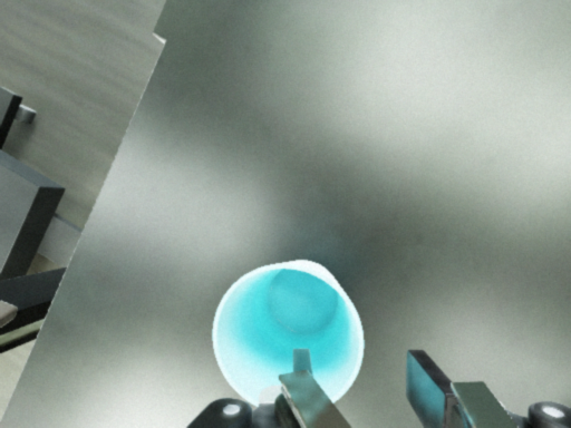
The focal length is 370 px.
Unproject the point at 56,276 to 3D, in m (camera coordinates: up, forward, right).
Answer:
(-0.131, 0.761, -0.475)

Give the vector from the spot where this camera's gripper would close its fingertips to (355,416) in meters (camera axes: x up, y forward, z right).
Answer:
(-0.080, 0.109, 0.020)

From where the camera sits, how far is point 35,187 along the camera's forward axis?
35.74 inches

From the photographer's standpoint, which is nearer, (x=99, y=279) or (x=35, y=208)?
(x=99, y=279)

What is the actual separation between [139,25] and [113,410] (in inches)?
41.99

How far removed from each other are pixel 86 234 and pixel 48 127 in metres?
1.023

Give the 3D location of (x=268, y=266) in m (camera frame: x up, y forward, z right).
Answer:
(-0.027, 0.186, -0.009)

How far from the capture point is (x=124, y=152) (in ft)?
0.938

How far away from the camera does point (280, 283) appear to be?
0.874 feet

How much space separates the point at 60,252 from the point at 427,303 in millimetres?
1037

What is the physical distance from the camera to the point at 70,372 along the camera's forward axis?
300 millimetres

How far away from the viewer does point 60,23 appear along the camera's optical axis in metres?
1.089

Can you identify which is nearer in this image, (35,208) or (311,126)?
(311,126)

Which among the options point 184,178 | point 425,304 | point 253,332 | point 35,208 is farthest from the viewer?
point 35,208

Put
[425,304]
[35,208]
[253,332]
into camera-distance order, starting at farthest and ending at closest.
[35,208], [425,304], [253,332]

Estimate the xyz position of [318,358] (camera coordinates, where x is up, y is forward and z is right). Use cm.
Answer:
(-9.0, 22.8, 2.0)

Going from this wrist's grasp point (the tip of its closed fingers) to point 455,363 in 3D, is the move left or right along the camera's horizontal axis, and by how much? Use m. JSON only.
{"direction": "right", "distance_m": 0.087}

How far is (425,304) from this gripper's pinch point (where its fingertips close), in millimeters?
119

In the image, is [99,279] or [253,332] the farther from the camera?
[99,279]

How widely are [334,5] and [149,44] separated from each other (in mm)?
958

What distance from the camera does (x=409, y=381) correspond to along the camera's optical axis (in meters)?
0.152

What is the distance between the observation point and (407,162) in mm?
254

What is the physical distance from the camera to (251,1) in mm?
267

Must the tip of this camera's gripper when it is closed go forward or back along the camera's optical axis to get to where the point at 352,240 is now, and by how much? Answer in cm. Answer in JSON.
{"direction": "forward", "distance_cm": 10.4}

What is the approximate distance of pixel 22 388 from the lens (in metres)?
0.308

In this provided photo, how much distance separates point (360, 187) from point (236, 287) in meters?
0.119

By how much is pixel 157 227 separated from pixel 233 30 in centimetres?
15.8
